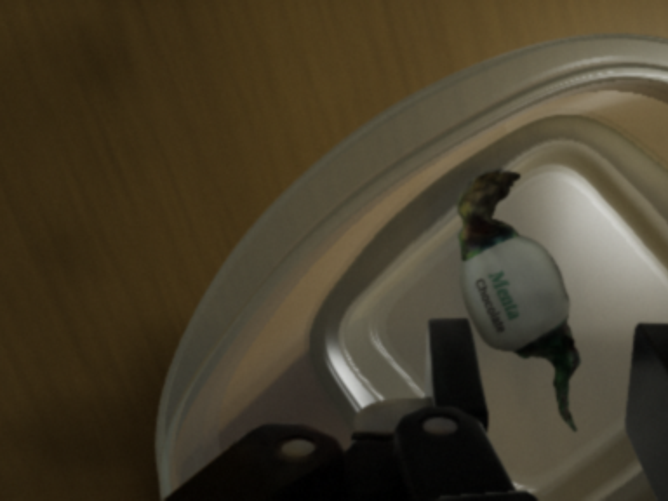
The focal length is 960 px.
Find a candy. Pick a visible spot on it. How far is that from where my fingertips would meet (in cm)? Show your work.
Where the fingertips would meet: at (545, 369), depth ≈ 17.1 cm
Candy: at (515, 310), depth ≈ 19.1 cm
Forward = object depth - fingertip depth = 19.1 - 17.1 = 2.0 cm
Right of the fingertips ≈ -0.3 cm
Down from the fingertips ≈ -0.9 cm
Straight-line distance = sqrt(forward^2 + right^2 + down^2) = sqrt(2.0^2 + (-0.3)^2 + (-0.9)^2) = 2.2 cm
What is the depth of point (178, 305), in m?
0.21
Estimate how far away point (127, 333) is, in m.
0.22
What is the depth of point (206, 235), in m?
0.21
